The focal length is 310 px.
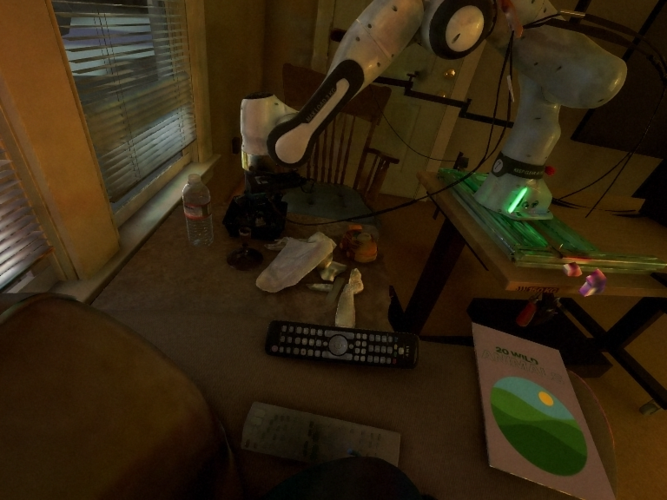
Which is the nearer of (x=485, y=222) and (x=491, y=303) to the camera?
(x=485, y=222)

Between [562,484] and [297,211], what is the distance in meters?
1.091

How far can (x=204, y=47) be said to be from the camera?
1138 millimetres

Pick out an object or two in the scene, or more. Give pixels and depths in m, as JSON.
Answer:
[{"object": "white crumpled cloth", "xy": [280, 277], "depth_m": 0.749}, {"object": "off-white strip", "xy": [345, 310], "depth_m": 0.716}, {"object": "chair", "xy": [363, 101], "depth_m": 1.478}, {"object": "orange toy", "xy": [365, 243], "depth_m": 0.865}, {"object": "black remote control", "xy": [387, 345], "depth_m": 0.423}, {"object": "book", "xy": [510, 381], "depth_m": 0.469}]

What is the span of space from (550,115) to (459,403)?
735 millimetres

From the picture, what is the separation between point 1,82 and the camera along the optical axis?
47.5 cm

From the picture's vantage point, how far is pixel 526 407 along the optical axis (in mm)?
440

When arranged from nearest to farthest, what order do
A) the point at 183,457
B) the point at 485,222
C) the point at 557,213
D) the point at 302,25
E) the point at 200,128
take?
the point at 183,457 < the point at 485,222 < the point at 557,213 < the point at 200,128 < the point at 302,25

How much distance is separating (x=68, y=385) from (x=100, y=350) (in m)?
0.033

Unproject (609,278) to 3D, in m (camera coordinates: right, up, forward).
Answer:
(0.674, -0.069, 0.746)

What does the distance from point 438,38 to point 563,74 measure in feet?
0.967

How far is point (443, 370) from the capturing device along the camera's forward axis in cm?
46.3

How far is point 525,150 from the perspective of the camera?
2.514 ft

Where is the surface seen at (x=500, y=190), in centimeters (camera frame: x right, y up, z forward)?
(45.5, 16.2, 83.1)

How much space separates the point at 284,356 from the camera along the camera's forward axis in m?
0.424

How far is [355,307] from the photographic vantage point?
73.7 cm

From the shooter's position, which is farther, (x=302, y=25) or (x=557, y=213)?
(x=302, y=25)

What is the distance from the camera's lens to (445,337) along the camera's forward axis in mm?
1316
